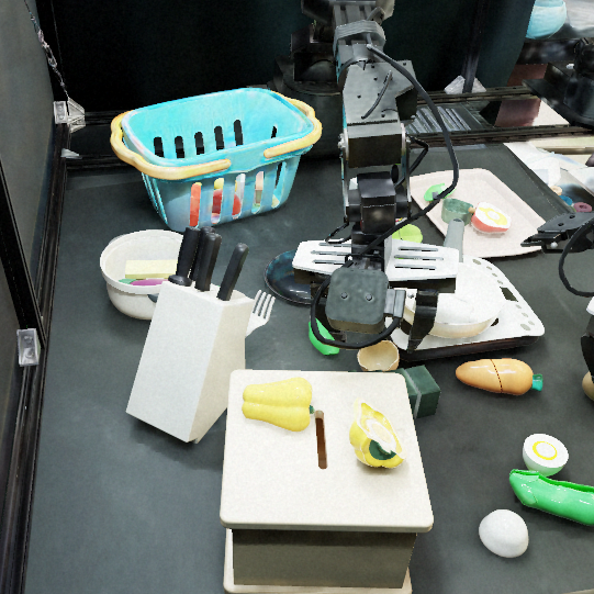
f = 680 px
[request] Which one's nearer, point (156, 30) or point (293, 475)?
[reply] point (293, 475)
[request] Which one's nearer, the teal basket at pixel (237, 103) or the toy kitchen knife at pixel (211, 243)?
[reply] the toy kitchen knife
[request] Which one's nearer, point (372, 271) or point (484, 70)?
[reply] point (372, 271)
[request] Which one's nearer, point (178, 64) or point (495, 210)?
[reply] point (495, 210)
[request] How far away does point (214, 273) sit from the point where this was shot?
[reply] 88.1cm
[request] How long would a straight line from the toy kitchen knife at pixel (211, 243) to the teal basket at pixel (237, 103) be?
[reply] 45.7cm
[request] I'd like to know the distance between point (484, 70) and point (293, 475).
[reply] 108.4cm
